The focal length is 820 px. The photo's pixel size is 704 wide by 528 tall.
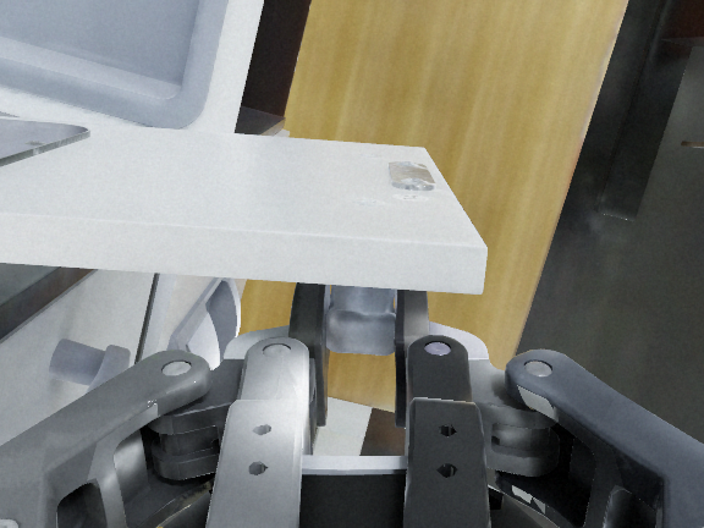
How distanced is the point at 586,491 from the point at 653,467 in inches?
1.03

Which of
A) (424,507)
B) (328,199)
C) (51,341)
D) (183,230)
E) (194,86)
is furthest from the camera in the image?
(194,86)

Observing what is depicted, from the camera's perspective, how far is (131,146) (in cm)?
23.5

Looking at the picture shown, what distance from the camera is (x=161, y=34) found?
547 millimetres

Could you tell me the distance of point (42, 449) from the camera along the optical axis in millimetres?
129

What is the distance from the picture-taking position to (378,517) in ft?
0.380

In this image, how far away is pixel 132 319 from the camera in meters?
0.402

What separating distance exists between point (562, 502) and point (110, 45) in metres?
0.487

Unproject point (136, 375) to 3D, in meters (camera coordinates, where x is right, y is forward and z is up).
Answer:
(-0.038, 0.146, -0.020)

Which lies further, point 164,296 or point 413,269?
point 164,296

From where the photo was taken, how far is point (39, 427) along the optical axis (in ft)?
0.439

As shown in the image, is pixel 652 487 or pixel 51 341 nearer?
pixel 652 487

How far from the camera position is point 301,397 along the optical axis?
0.451ft

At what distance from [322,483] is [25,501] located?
0.042m

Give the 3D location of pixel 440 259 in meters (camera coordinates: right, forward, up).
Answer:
(0.016, 0.143, 0.001)

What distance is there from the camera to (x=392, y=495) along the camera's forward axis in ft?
0.393

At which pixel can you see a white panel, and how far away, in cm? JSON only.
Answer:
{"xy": [121, 176], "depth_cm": 18.5}
